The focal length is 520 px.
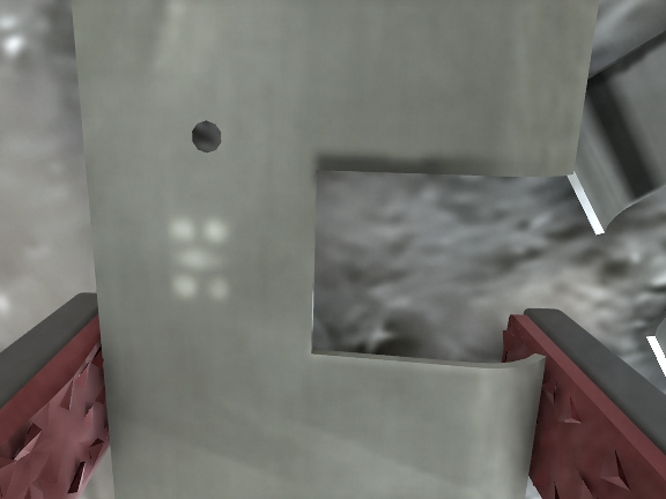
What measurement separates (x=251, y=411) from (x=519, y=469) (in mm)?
32

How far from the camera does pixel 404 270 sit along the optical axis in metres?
0.097

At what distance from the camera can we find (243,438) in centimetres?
6.2

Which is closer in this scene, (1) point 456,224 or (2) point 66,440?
(2) point 66,440

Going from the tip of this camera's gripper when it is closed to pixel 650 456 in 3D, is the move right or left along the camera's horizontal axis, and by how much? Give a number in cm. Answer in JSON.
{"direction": "right", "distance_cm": 2.9}

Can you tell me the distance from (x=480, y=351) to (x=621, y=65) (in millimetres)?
53

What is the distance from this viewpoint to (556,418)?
5.9cm

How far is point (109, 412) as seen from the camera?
0.207 feet

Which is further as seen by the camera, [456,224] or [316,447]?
[456,224]

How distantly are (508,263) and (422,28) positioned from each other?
56 mm

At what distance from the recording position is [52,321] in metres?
0.062

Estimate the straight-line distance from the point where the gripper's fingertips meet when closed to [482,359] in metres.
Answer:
0.039

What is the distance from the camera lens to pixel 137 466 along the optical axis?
0.212ft

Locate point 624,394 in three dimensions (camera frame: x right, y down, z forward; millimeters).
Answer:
(29, 14, 53)

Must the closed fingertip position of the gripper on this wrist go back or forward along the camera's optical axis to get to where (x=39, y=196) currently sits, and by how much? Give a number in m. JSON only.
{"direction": "forward", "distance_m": 0.018}

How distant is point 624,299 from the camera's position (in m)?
0.095

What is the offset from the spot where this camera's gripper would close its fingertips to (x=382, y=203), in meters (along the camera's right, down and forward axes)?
(0.011, -0.024, 0.018)

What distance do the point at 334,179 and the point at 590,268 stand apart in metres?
0.047

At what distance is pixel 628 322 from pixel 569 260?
0.053ft

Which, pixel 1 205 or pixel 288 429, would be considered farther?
pixel 1 205

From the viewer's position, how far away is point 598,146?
0.082 metres

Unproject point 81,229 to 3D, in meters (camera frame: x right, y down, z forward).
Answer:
(-0.047, -0.004, 0.095)

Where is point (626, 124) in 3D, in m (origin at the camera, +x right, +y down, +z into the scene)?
(0.044, -0.019, 0.081)

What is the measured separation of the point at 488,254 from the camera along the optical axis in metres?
0.094
